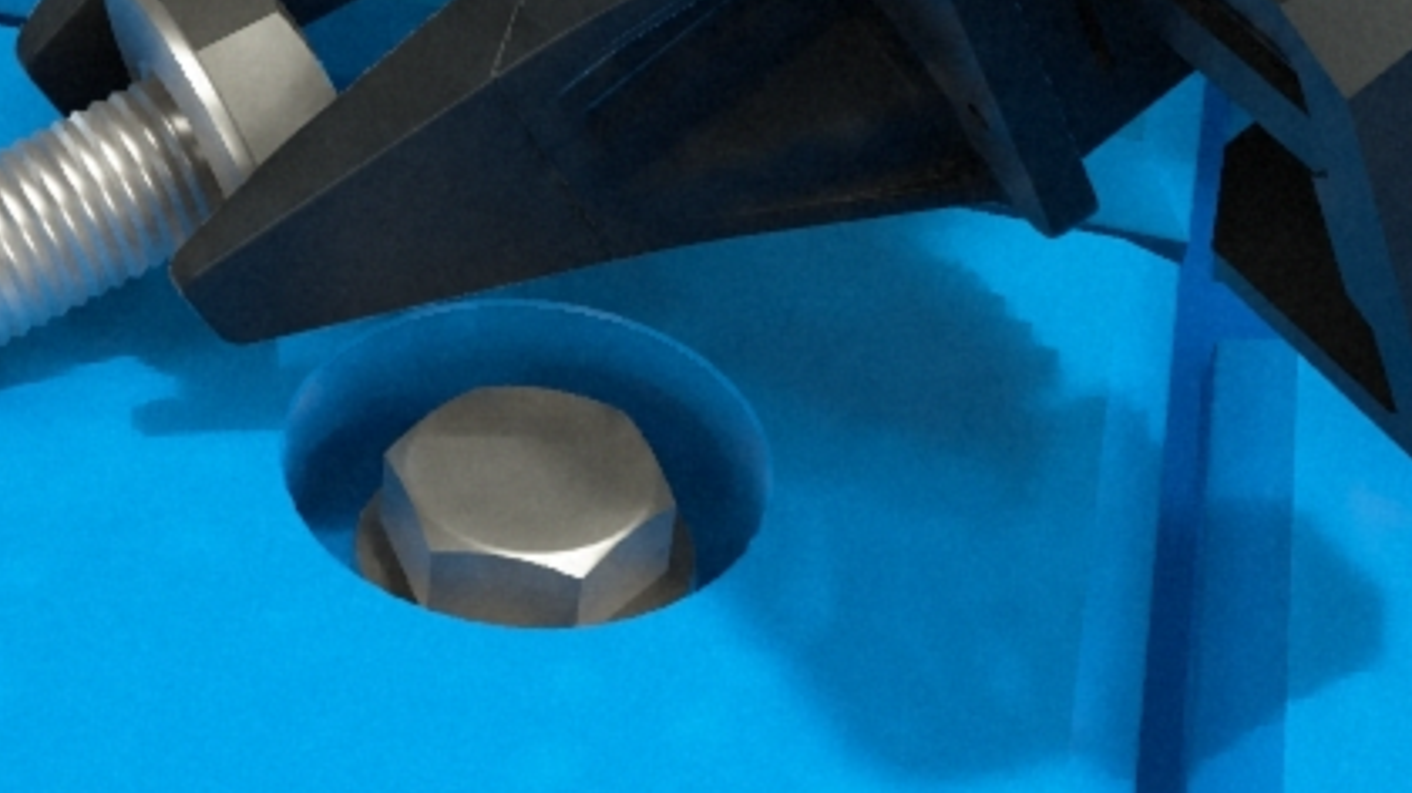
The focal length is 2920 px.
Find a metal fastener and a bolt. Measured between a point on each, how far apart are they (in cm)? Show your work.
Metal fastener: at (173, 52), depth: about 25.7 cm
Bolt: at (526, 462), depth: about 27.1 cm
Difference across the image: about 4.7 cm
Depth difference = 27.1 - 25.7 = 1.4 cm
Distance = sqrt(difference across the image^2 + depth difference^2) = sqrt(4.7^2 + 1.4^2) = 4.9 cm
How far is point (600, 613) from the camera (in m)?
0.269
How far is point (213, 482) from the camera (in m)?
0.263
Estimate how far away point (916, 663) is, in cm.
25.5
